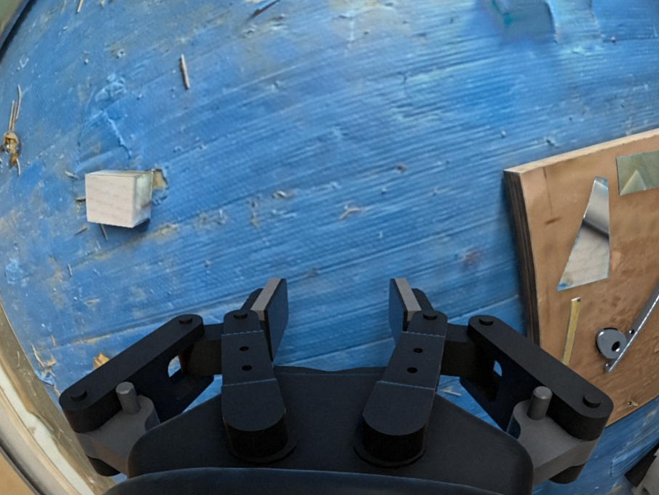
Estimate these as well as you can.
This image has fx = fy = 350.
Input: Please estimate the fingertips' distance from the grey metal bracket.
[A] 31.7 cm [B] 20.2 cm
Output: B
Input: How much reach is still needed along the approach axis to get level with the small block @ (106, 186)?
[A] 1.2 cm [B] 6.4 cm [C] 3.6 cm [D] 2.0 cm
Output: C
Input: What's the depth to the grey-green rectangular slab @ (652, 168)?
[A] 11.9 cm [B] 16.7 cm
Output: B
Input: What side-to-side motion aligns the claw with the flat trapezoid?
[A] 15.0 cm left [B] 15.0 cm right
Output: B
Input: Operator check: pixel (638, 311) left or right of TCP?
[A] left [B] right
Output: B
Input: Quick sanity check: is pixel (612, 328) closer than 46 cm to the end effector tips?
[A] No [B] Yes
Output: B
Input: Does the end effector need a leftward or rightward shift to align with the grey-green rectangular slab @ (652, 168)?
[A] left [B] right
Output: B
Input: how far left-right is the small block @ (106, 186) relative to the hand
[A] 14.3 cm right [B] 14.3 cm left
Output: B
